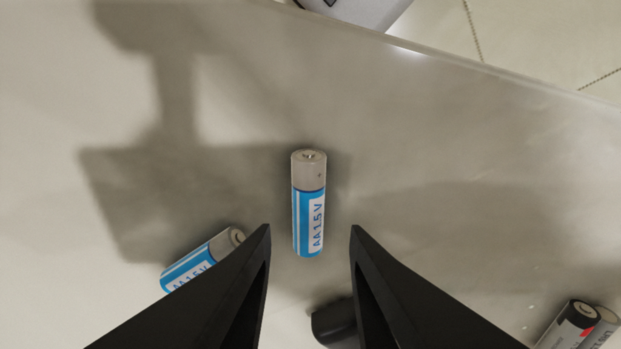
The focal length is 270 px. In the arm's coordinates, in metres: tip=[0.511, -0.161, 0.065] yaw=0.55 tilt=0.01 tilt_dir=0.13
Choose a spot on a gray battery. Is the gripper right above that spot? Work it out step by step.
Gray battery: at (578, 313)
Spot straight below the gripper: (310, 230)
Offset right in the image ≈ 0.151 m
Offset up in the image ≈ -0.061 m
Image right, in the arm's axes = (cos(yaw), sin(yaw)) = (cos(0.55), sin(0.55)) = (0.853, 0.523)
Image up, in the arm's axes = (-sin(yaw), cos(yaw)) = (-0.523, 0.853)
Move = offset right × image right + offset up × image up = 0.151 × (0.853, 0.523) + (-0.061) × (-0.523, 0.853) = (0.161, 0.027) m
New position = tip + move = (0.511, -0.161) + (0.161, 0.027) = (0.672, -0.134) m
Length of the move = √(0.161² + 0.027²) = 0.163 m
Lined up (within 0.02 m)? 0.163 ≥ 0.02, so no
